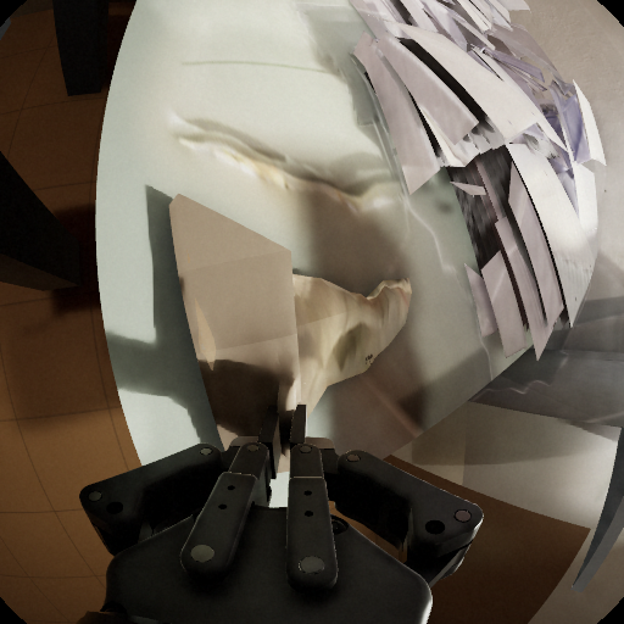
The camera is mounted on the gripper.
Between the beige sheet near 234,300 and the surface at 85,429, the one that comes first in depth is the beige sheet near 234,300.
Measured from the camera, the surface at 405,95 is 217 mm away.
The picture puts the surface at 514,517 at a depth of 575 mm.
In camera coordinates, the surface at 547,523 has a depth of 475 mm.
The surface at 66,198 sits 620 mm from the camera.
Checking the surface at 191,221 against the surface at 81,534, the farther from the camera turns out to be the surface at 81,534.
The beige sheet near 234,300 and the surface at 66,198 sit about 919 mm from each other.
